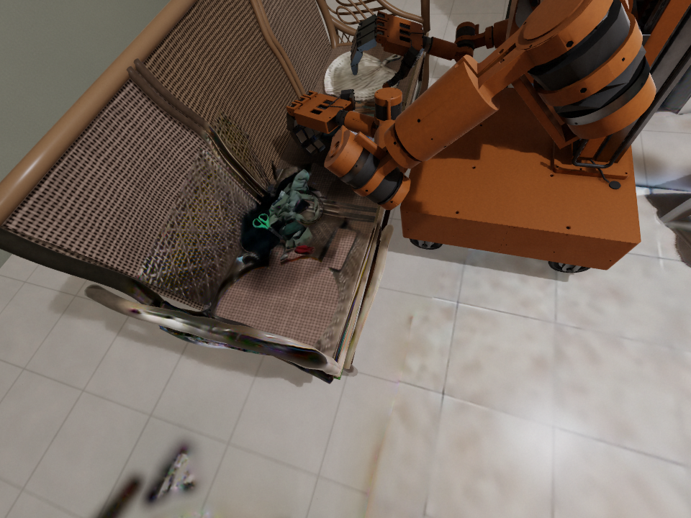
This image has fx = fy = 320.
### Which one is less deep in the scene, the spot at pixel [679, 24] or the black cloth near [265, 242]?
The spot at pixel [679, 24]

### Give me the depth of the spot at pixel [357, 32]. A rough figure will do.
105cm

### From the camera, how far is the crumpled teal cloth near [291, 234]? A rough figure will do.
100cm

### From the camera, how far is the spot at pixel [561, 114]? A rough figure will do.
40cm

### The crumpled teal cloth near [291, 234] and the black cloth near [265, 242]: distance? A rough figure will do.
9cm

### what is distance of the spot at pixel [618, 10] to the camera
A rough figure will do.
30cm

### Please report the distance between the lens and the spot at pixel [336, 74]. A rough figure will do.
133cm

